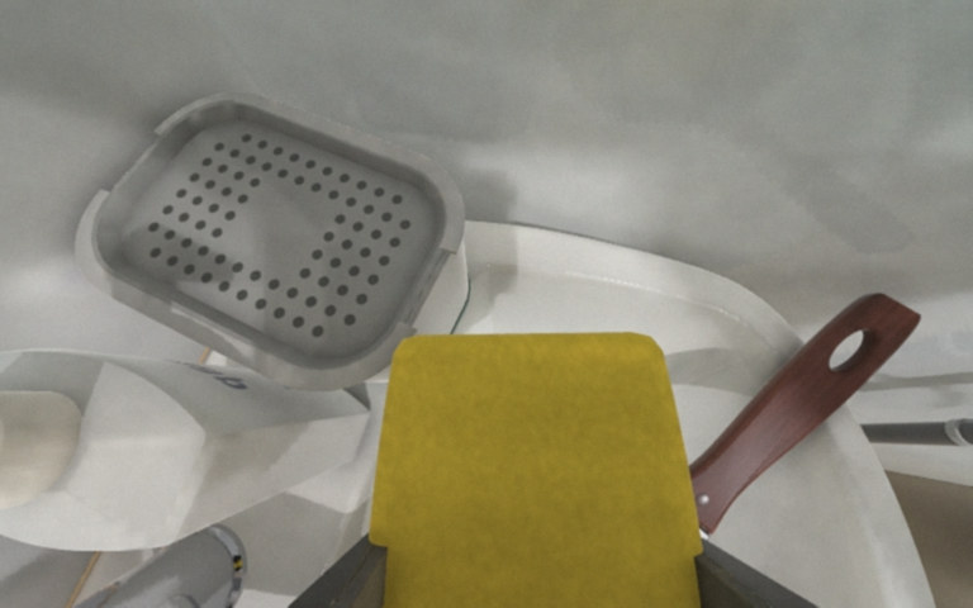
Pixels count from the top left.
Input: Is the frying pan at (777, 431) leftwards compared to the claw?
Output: nope
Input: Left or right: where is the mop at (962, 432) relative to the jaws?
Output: right
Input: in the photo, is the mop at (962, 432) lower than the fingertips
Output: nope
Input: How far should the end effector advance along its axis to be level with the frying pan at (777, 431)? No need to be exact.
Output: 10 cm
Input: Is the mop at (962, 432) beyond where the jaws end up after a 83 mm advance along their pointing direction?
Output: yep
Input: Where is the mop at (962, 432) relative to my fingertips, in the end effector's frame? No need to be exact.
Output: 38 cm to the right, 8 cm down and 18 cm forward
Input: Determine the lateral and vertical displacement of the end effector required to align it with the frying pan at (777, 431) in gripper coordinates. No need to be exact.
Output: 15 cm to the right and 3 cm down
